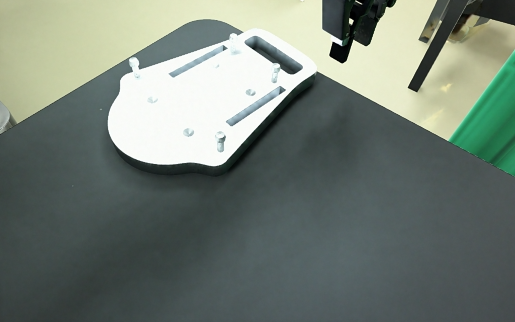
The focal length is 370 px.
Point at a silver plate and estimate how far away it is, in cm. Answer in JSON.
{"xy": [193, 114], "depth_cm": 43.8}
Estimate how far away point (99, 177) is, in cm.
40.2
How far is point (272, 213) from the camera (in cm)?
38.9
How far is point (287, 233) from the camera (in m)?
0.38
